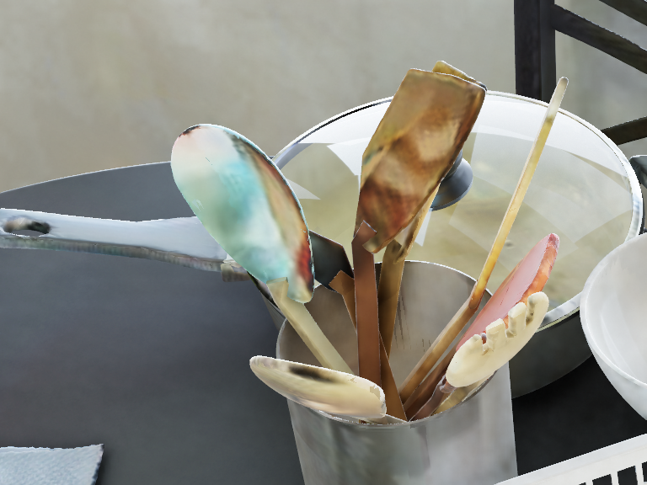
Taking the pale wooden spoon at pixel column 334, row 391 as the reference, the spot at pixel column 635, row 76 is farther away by 0.722 m.
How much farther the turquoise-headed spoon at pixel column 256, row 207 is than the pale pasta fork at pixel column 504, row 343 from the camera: 0.131 m.
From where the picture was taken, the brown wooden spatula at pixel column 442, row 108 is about 0.829 m away.
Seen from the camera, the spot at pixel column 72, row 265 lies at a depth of 1.163 m.
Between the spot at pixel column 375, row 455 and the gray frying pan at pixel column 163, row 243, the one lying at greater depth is the gray frying pan at pixel column 163, row 243.
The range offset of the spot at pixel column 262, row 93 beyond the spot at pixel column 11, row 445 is 0.689 m.
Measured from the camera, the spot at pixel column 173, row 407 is 1.032 m away.
